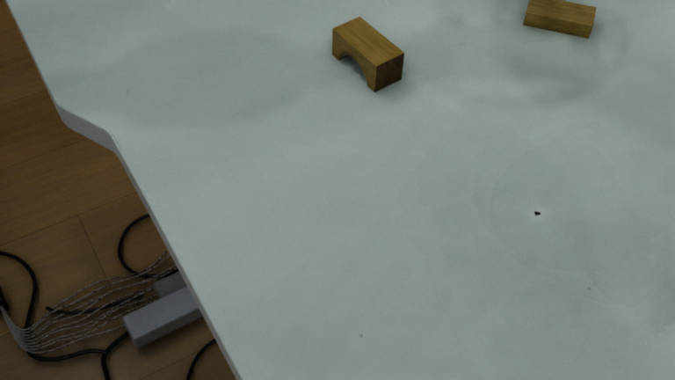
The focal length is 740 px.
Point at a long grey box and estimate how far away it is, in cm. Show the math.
Position in the image: (167, 318)
Endpoints: (154, 301), (169, 332)
Apparent size = sqrt((169 - 154)**2 + (332 - 301)**2) = 34 px
Actual size ~ 6.1 cm
Depth = focal length * actual size / apparent size = 740 * 6.1 / 34 = 132.8 cm
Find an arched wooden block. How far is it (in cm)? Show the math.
Position in the image: (366, 53)
Endpoints: (337, 26), (398, 80)
Apparent size = sqrt((398 - 337)**2 + (80 - 26)**2) = 81 px
Actual size ~ 6.8 cm
Depth = focal length * actual size / apparent size = 740 * 6.8 / 81 = 62.1 cm
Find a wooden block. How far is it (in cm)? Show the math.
Position in the image: (564, 23)
Endpoints: (526, 9), (593, 23)
Apparent size = sqrt((593 - 526)**2 + (23 - 9)**2) = 68 px
Actual size ~ 5.8 cm
Depth = focal length * actual size / apparent size = 740 * 5.8 / 68 = 63.1 cm
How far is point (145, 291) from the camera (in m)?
1.343
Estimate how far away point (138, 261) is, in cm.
141.0
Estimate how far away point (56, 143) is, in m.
1.608
